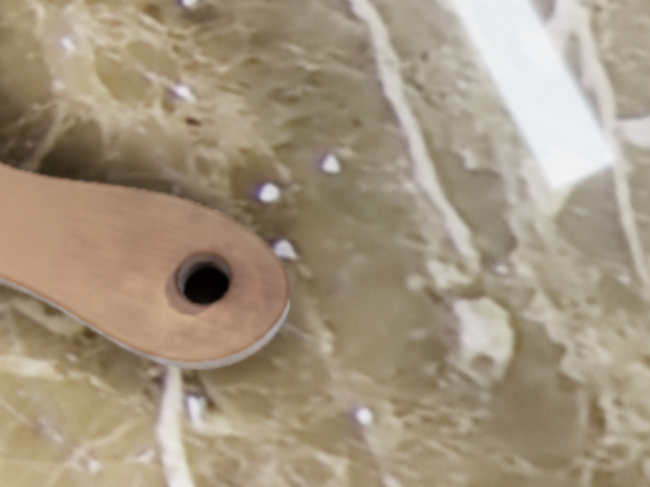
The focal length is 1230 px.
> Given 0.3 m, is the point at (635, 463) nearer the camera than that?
yes
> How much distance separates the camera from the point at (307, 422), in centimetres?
24.8
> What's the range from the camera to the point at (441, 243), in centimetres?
25.7
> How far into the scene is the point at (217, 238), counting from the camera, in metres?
0.237
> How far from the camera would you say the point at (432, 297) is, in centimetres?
25.4
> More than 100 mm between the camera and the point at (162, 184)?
yes
